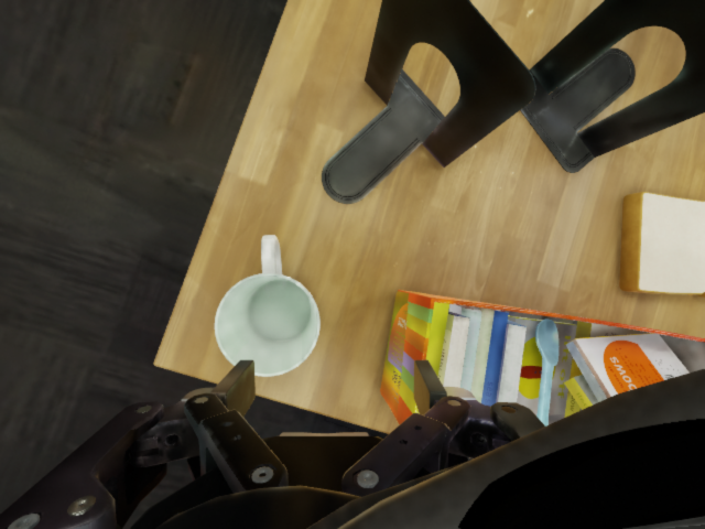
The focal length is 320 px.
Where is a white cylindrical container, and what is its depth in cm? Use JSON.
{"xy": [253, 308], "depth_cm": 30.6}
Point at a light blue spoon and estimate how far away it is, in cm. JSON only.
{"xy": [544, 333], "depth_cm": 30.6}
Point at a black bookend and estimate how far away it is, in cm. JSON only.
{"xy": [429, 22], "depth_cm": 20.7}
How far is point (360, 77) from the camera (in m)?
0.33
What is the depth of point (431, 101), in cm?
33.3
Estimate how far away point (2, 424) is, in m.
0.94
